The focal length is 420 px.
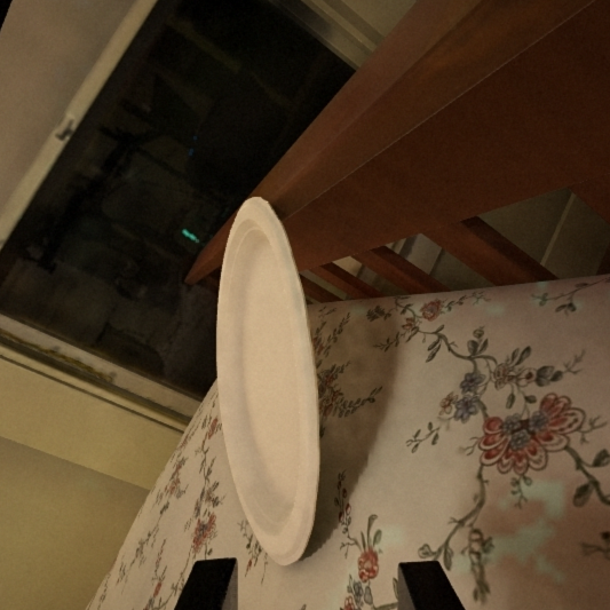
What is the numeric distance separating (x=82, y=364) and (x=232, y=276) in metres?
0.532

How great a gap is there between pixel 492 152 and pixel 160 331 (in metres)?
0.755

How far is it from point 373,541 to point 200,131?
0.824 m

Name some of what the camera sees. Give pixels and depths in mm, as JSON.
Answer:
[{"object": "paper plate", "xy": [278, 393], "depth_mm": 302}]

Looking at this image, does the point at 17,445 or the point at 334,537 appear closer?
the point at 334,537

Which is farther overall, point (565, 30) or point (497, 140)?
point (497, 140)

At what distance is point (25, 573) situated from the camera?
0.721 meters

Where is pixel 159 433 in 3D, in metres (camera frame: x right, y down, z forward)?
(-0.267, 0.236, 0.768)

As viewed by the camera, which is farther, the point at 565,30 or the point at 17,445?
the point at 17,445

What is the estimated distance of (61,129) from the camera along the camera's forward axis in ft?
2.338

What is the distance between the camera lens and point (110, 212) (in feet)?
2.597

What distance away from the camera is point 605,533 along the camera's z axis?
0.130m

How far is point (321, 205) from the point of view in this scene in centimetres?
30.1

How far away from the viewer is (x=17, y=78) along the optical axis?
2.269ft

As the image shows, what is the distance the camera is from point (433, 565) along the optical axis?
67 millimetres

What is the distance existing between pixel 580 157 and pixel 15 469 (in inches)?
34.57

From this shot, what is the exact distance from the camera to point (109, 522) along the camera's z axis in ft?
2.497

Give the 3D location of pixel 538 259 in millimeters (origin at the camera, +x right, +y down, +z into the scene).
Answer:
(590, -115, 1063)
